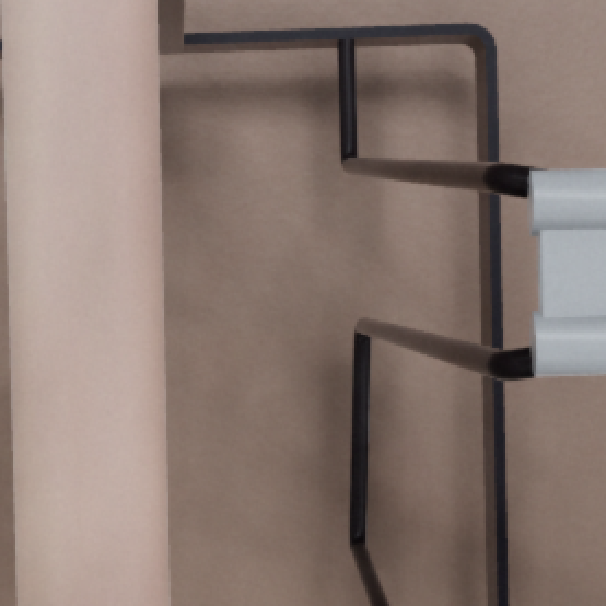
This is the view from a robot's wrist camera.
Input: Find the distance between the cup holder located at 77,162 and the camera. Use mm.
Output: 138 mm, roughly.
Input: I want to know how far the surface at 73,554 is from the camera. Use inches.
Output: Around 5.5 in.
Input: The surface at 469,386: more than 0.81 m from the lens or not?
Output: no
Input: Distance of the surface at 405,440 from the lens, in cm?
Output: 33.9 cm from the camera.
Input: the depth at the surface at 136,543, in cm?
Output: Close to 14.0 cm.
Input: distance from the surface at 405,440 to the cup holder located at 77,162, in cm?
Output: About 20.8 cm apart.
